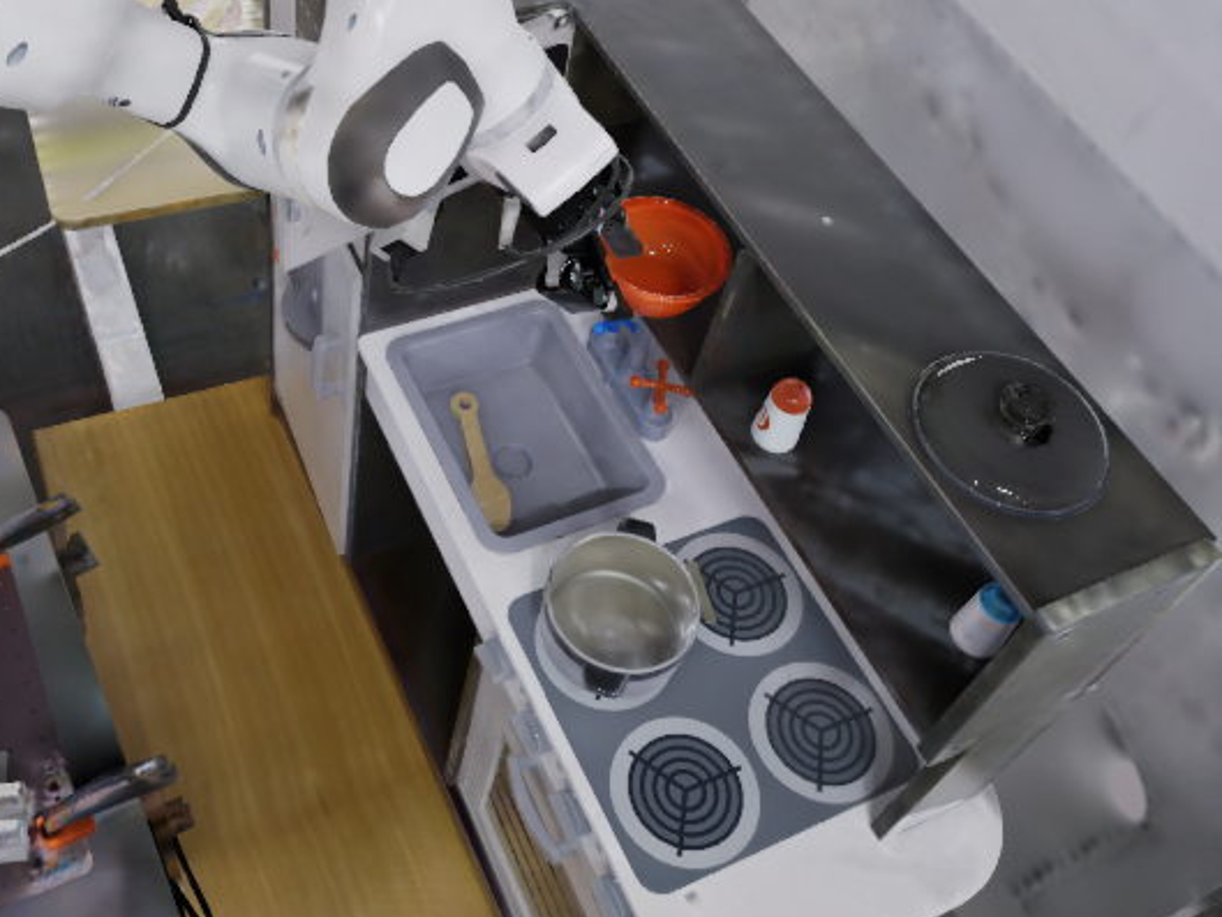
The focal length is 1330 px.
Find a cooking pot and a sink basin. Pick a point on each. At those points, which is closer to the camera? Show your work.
Cooking pot: pixel (599, 590), depth ≈ 112.6 cm
Sink basin: pixel (534, 370), depth ≈ 136.6 cm
Depths: 112.6 < 136.6
Closer: cooking pot
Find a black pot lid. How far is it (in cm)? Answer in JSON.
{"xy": [1045, 465], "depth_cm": 77.7}
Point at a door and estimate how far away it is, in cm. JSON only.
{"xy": [326, 294], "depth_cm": 135.6}
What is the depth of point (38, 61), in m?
0.583
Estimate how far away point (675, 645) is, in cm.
109.9
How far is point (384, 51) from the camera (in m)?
0.735
